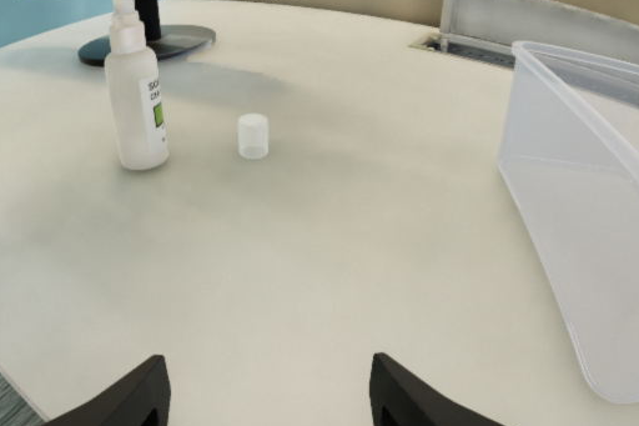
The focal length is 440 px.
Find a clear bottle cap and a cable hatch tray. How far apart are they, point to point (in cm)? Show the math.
Clear bottle cap: pixel (251, 148), depth ≈ 31.1 cm
Cable hatch tray: pixel (432, 38), depth ≈ 66.2 cm
Offset across the image ≈ 33.8 cm
Depth offset = 66.2 - 31.1 = 35.1 cm
Straight-line distance = sqrt(offset across the image^2 + depth offset^2) = sqrt(33.8^2 + 35.1^2) = 48.7 cm
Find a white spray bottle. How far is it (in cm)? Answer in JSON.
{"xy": [137, 69], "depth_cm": 26.3}
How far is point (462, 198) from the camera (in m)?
0.278
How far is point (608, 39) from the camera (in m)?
0.550
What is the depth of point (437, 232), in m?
0.247
